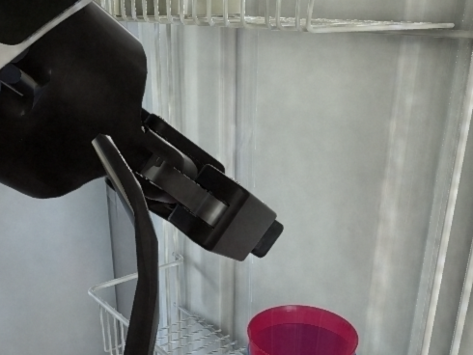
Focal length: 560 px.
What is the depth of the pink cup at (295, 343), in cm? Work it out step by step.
Actual span ≈ 7.6 cm
Opposite edges: (248, 337), (355, 351)
Span in pixels = sqrt((355 - 248)^2 + (351 - 337)^2) = 108 px
Distance = focal length * actual span / span in pixels = 560 * 7.6 / 108 = 39.4 cm
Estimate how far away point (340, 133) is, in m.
0.403
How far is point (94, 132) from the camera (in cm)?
18.9
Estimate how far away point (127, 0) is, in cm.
38.1
